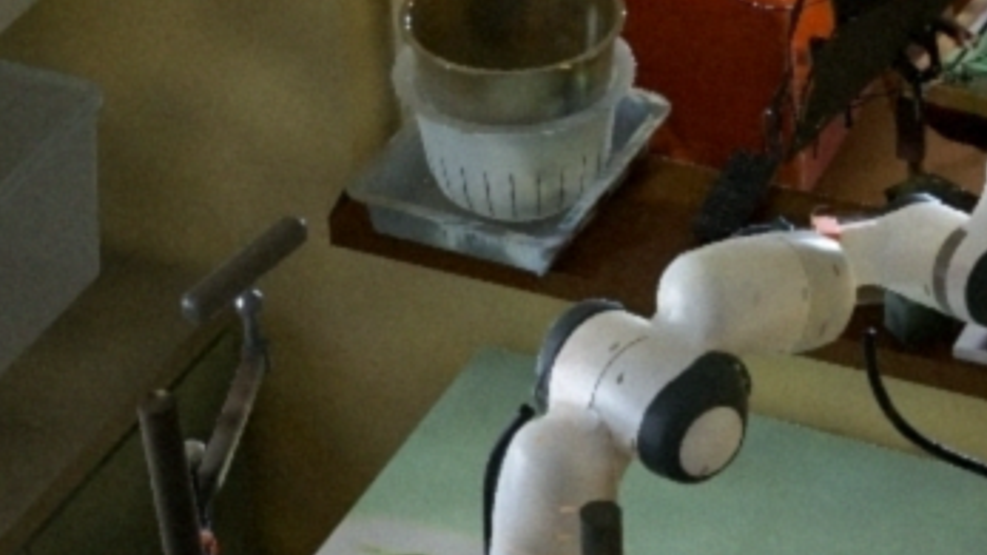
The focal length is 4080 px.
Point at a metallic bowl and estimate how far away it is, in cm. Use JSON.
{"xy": [519, 61], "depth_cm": 455.6}
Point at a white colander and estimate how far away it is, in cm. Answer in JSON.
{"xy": [513, 160], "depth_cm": 440.4}
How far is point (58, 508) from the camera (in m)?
4.449
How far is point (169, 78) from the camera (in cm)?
457.0
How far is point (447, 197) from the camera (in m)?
4.546
